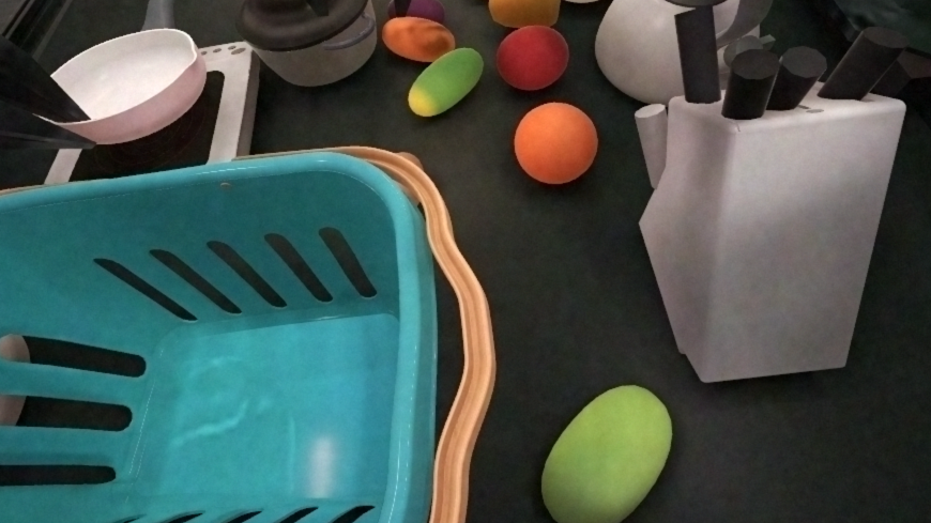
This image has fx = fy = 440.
The true width of the knife at pixel column 859, row 66 is 1.6 cm.
The knife at pixel column 859, row 66 and the blue basket at pixel column 269, row 381 sit about 34.4 cm from each other.
In camera coordinates, the white knife block has a depth of 20.2 cm.
